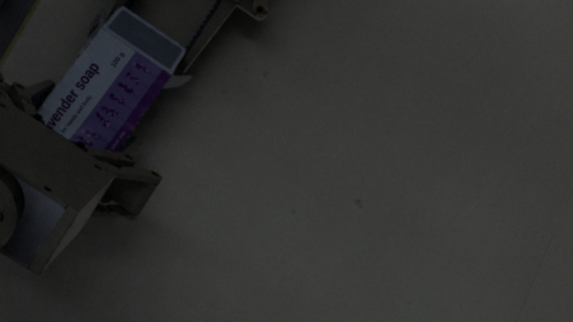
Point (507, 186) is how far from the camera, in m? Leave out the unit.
0.811
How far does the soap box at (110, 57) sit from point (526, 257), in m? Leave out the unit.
0.323
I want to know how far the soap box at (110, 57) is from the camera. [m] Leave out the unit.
0.731
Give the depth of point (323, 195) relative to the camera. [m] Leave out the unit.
0.787
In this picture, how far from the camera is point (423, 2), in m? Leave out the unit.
0.823
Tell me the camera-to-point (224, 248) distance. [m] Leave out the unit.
0.769
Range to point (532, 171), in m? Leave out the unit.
0.817
